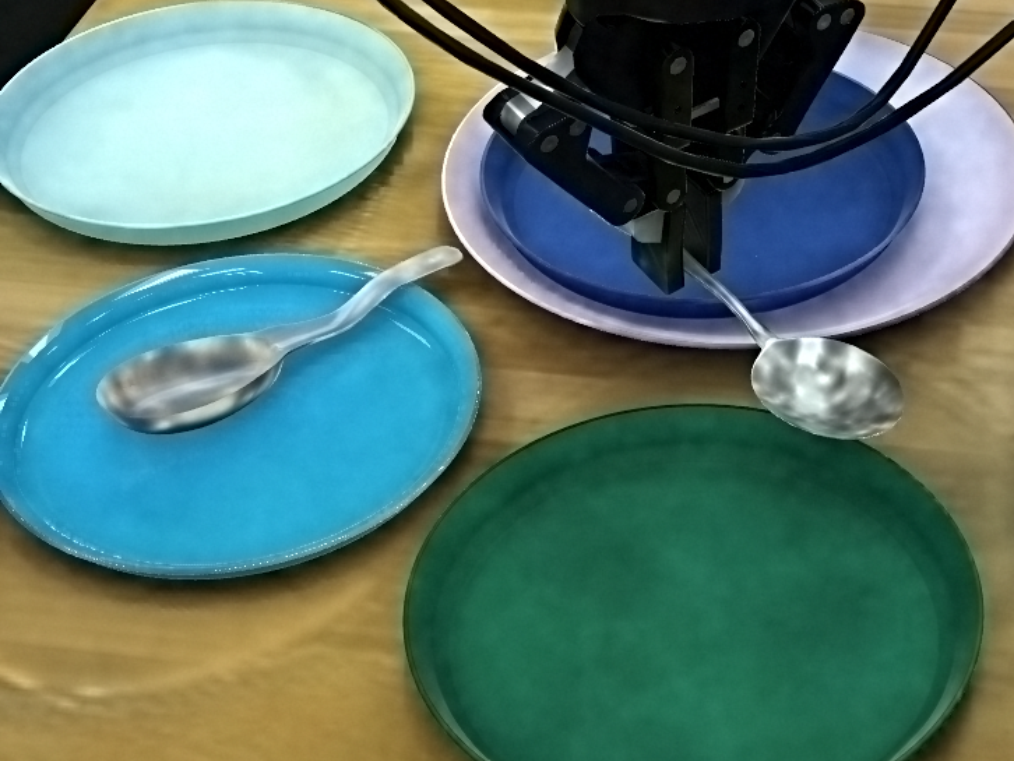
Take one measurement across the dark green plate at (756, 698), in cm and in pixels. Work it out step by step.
Actual size ≈ 18.5 cm
Edges: (402, 620), (982, 620)
Apparent size = 982 - 402 = 580 px
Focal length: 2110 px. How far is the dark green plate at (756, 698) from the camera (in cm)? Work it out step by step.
Distance = focal length · actual size / apparent size = 2110 · 18.5 / 580 = 67.3 cm
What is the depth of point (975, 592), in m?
0.677
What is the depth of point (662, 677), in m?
0.669
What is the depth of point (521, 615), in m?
0.693
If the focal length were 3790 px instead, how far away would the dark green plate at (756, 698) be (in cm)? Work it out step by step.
Distance = focal length · actual size / apparent size = 3790 · 18.5 / 580 = 120.9 cm
